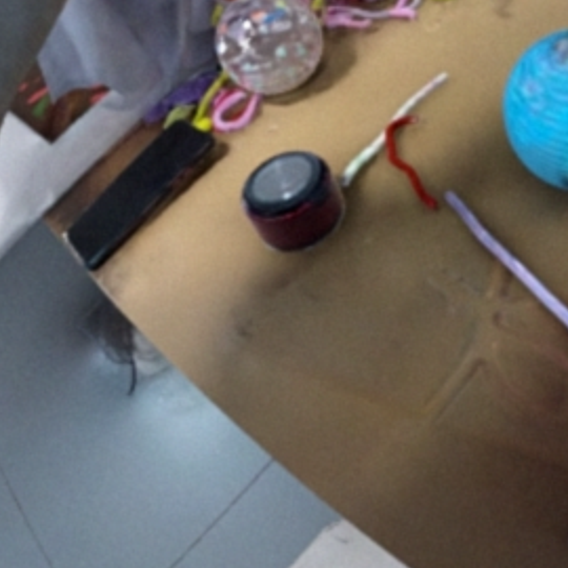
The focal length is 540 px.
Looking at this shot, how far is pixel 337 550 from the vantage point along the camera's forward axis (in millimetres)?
723

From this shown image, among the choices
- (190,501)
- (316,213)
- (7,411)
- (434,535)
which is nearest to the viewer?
(434,535)

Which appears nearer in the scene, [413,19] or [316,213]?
[316,213]

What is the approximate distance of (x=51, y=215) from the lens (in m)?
0.554

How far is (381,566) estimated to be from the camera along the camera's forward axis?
686 millimetres

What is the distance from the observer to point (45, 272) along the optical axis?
1817mm

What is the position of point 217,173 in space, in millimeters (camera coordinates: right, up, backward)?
(-61, 100, -479)

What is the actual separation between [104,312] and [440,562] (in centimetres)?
147.4

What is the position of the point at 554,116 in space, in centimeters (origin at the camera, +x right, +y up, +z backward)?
(14.9, 8.8, -26.0)

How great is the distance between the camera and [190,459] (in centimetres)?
118.8

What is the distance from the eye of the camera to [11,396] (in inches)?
60.06

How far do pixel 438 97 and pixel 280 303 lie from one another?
223mm

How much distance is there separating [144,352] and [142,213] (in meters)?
1.021

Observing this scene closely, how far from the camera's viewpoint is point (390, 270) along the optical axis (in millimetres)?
350

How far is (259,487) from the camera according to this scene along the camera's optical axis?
109.1cm

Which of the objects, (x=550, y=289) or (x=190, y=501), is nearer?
(x=550, y=289)

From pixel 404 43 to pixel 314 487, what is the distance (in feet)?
1.373
